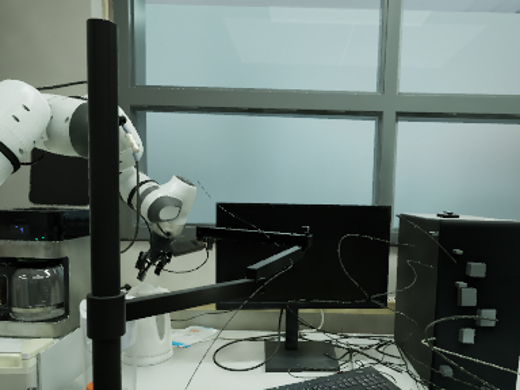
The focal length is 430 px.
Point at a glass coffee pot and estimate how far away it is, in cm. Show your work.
Position in the image: (38, 293)
Edge pixels: (23, 261), (23, 320)
Span in the image = 320 - 261 = 59 px
True span ~ 16.3 cm
Distance = focal length * true span / span in the image = 430 * 16.3 / 59 = 118.8 cm
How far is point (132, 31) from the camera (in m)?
1.60
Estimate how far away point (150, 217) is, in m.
1.16
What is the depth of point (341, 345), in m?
1.56
